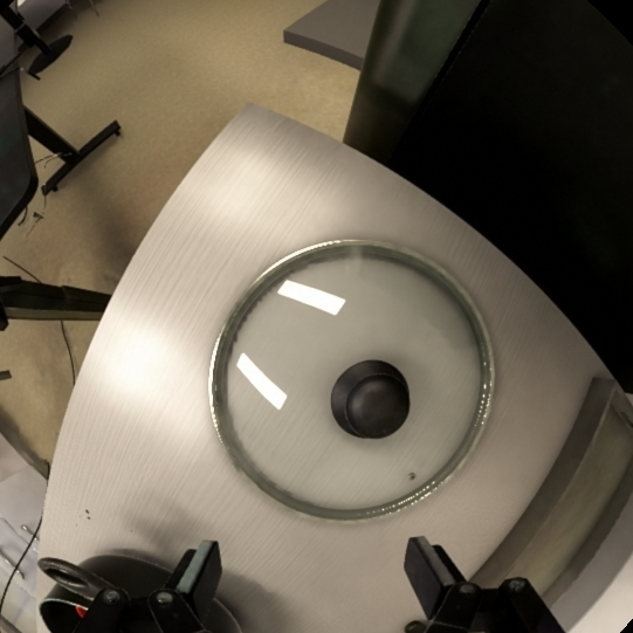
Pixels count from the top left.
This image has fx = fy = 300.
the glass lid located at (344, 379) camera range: 21 centimeters
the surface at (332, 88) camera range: 124 centimeters
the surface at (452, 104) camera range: 23 centimeters
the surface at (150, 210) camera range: 115 centimeters
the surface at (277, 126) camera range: 25 centimeters
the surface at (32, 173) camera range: 19 centimeters
